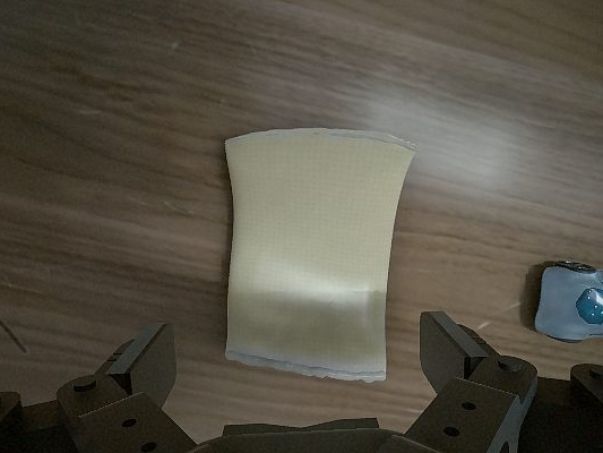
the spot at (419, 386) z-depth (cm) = 20.0
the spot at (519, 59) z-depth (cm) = 17.8
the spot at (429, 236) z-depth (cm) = 18.9
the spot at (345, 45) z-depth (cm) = 17.6
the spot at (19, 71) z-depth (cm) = 17.6
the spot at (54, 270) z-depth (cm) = 18.9
